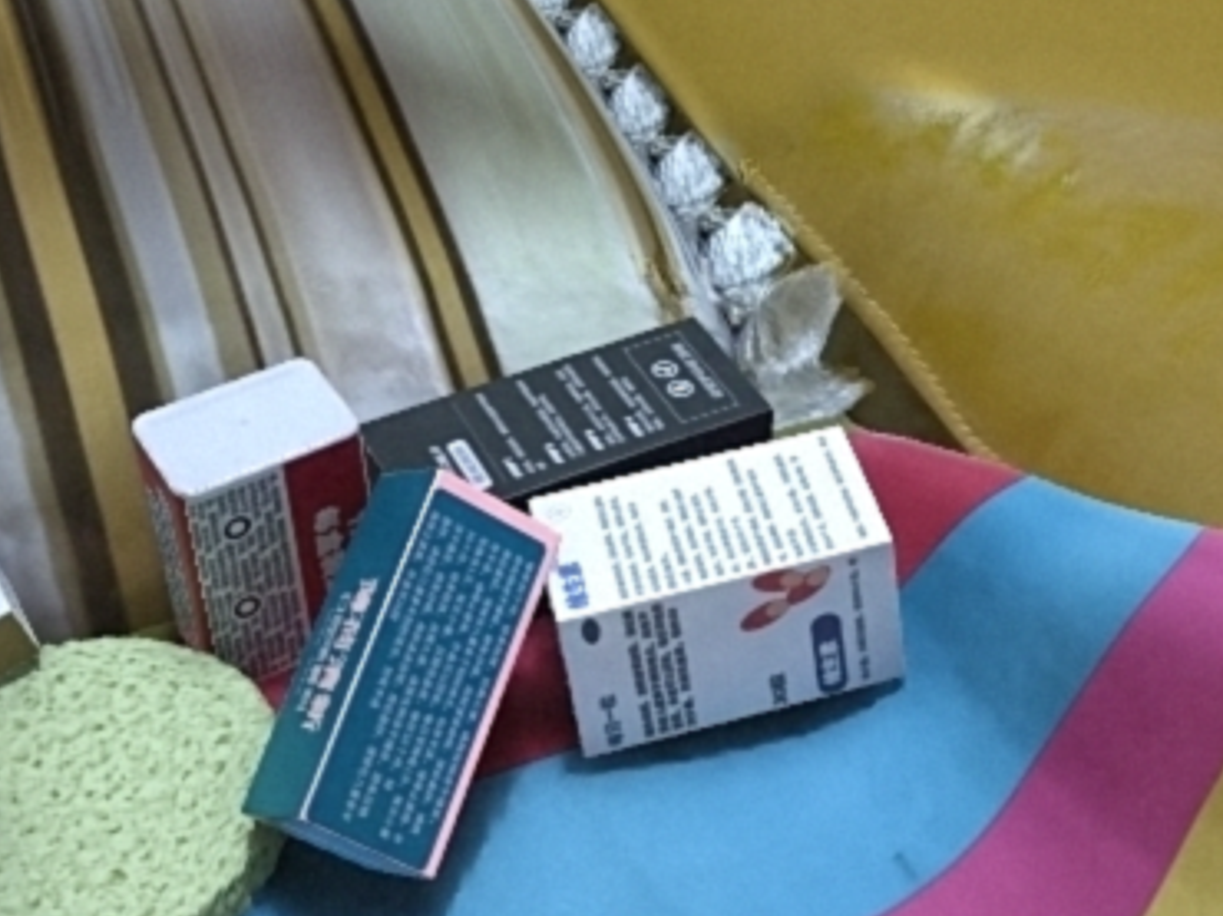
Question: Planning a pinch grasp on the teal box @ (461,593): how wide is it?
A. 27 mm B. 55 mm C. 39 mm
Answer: C

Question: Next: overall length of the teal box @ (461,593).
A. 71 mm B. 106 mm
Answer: A

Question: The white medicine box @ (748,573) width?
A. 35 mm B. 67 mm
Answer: B

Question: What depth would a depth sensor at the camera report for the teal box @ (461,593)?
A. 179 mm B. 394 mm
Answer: B

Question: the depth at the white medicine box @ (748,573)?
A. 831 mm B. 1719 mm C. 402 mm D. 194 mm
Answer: C

